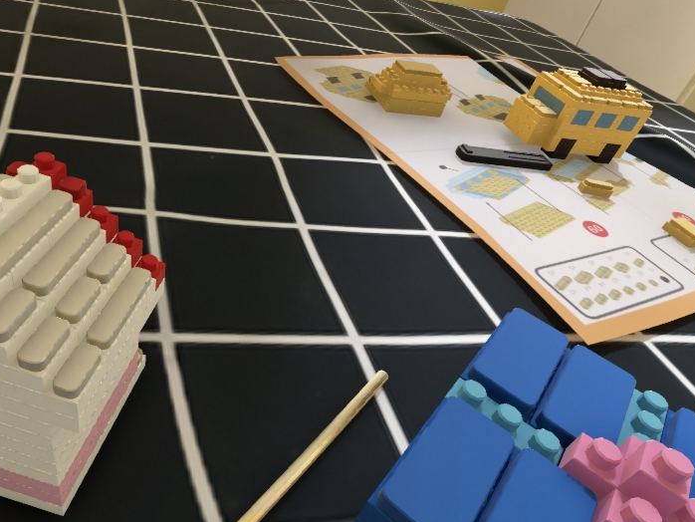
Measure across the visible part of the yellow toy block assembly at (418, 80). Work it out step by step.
Actual span ≈ 3.3 cm
Opposite edges: (372, 76), (447, 84)
Span in the image = √((447 − 372)² + (84 − 76)²) = 75 px
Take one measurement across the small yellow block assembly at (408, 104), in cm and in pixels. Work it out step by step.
Actual span ≈ 3.4 cm
Opposite edges: (368, 90), (440, 116)
Span in the image = √((440 − 368)² + (116 − 90)²) = 77 px
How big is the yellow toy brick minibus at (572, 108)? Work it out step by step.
Actual span ≈ 4.9 cm
Opposite edges: (533, 82), (627, 147)
Span in the image = √((627 − 533)² + (147 − 82)²) = 114 px
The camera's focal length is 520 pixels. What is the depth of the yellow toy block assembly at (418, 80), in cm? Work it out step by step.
Depth = focal length × actual span / span in the image = 520 × 3.3 / 75 = 22.9 cm
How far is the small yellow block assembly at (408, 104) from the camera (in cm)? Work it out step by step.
Depth = focal length × actual span / span in the image = 520 × 3.4 / 77 = 23.0 cm
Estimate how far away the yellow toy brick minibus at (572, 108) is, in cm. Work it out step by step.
Depth = focal length × actual span / span in the image = 520 × 4.9 / 114 = 22.4 cm
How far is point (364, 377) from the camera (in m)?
0.11
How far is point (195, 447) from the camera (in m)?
0.09
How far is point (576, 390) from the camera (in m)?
0.06
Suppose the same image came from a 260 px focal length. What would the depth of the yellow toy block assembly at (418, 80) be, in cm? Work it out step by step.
Depth = focal length × actual span / span in the image = 260 × 3.3 / 75 = 11.4 cm
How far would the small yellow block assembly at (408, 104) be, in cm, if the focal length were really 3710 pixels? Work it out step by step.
Depth = focal length × actual span / span in the image = 3710 × 3.4 / 77 = 163.8 cm
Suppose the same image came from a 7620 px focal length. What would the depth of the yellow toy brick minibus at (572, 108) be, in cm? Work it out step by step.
Depth = focal length × actual span / span in the image = 7620 × 4.9 / 114 = 327.5 cm
